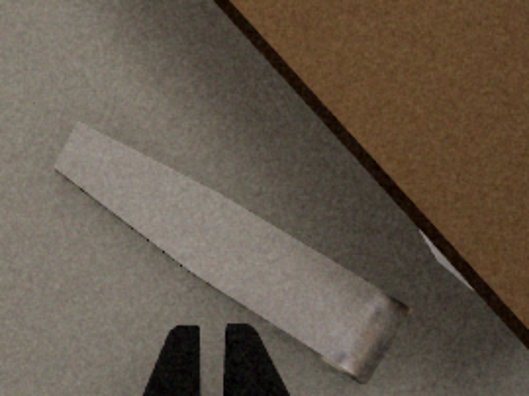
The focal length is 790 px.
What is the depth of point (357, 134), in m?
0.105
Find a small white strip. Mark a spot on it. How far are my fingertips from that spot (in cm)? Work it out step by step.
Where the fingertips would meet: pixel (211, 356), depth ≈ 9.7 cm
Small white strip: pixel (204, 244), depth ≈ 14.0 cm
Ahead = object depth - fingertip depth = 14.0 - 9.7 = 4.3 cm
Right of the fingertips ≈ 0.0 cm
Down from the fingertips ≈ -1.1 cm
Distance = √(ahead² + right² + down²) = √(4.3² + 0.0² + (-1.1)²) = 4.4 cm
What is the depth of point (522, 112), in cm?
10.0
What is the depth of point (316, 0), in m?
0.107
